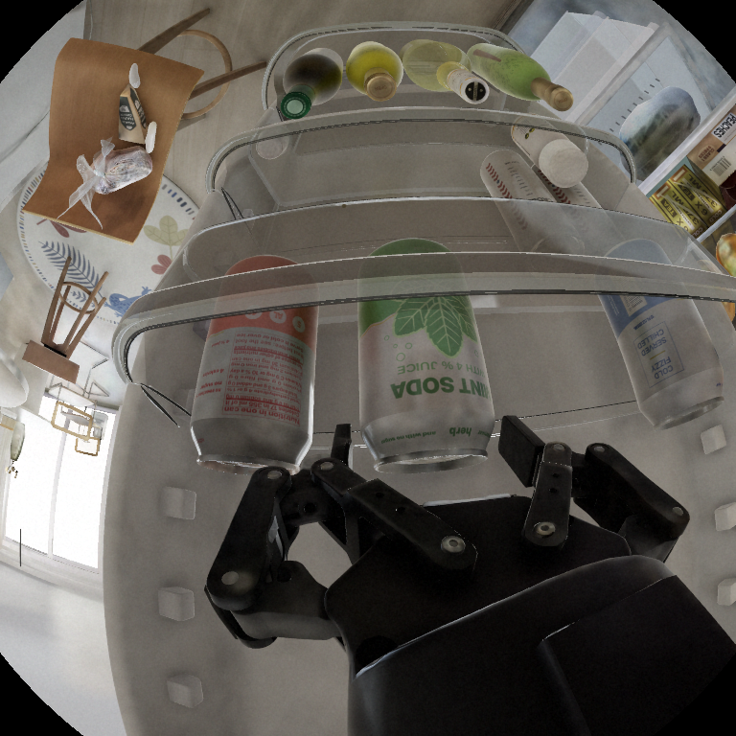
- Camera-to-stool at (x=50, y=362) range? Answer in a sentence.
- The z-distance from the camera to the stool at (x=50, y=362) is 1067 mm.
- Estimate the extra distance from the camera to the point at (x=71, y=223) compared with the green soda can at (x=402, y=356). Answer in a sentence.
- The distance from the camera to the point at (x=71, y=223) exceeds that to the green soda can at (x=402, y=356) by 312 mm.
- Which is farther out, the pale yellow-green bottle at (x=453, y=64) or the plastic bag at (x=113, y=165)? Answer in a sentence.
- In this photo, of the pale yellow-green bottle at (x=453, y=64) and the plastic bag at (x=113, y=165), the more distant one is the plastic bag.
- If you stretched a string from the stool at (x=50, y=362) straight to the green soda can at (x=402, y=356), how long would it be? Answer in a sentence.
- The 3D distance between the stool at (x=50, y=362) and the green soda can at (x=402, y=356) comes to 1890 mm.
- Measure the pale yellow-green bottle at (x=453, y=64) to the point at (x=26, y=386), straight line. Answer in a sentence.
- The vector from the pale yellow-green bottle at (x=453, y=64) to the point at (x=26, y=386) has a length of 1711 mm.
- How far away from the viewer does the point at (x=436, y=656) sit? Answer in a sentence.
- As far as I can tell, the point at (x=436, y=656) is 30 mm from the camera.
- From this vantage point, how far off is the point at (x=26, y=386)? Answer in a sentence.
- In this image, the depth of the point at (x=26, y=386) is roughly 809 mm.
